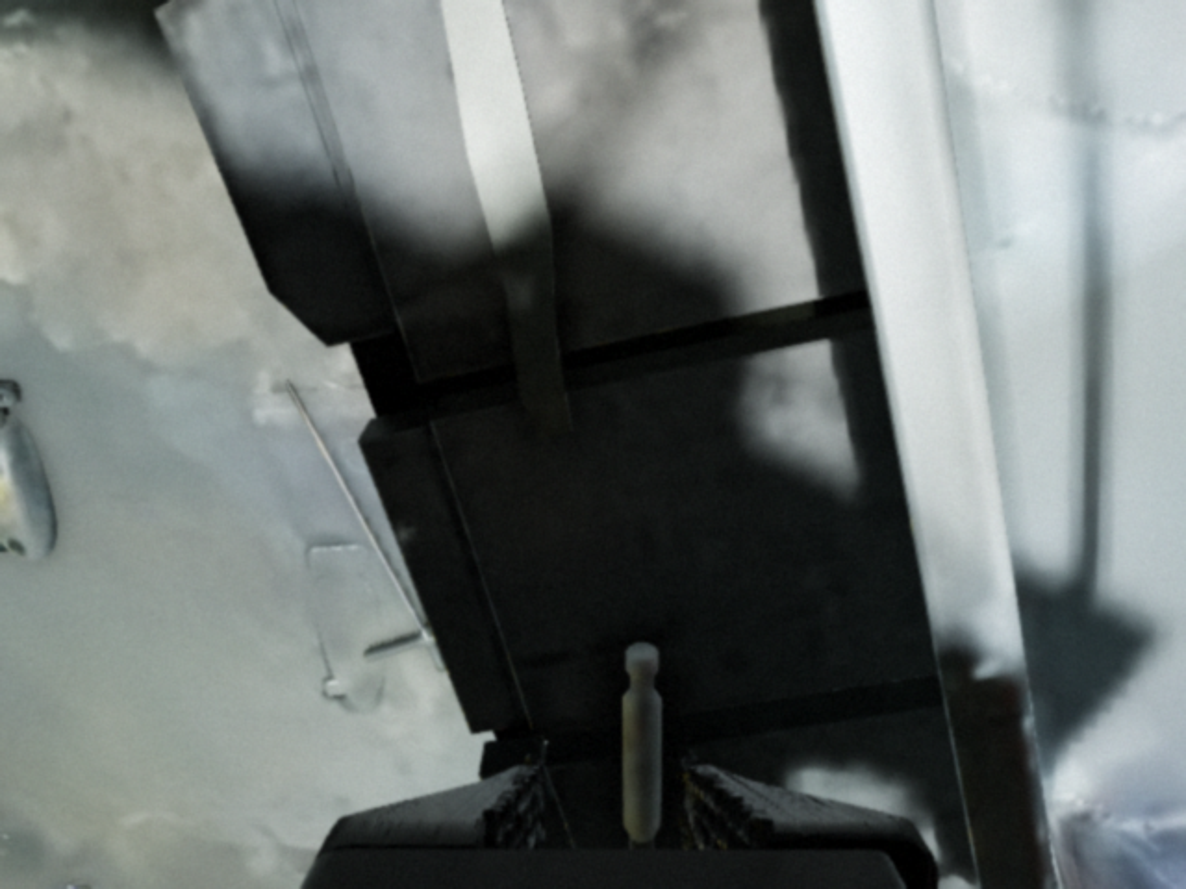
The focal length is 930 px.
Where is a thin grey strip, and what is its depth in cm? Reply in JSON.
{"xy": [473, 41], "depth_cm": 14.1}
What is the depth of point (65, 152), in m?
0.454
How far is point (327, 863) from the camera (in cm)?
10.9
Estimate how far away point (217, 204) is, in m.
0.462
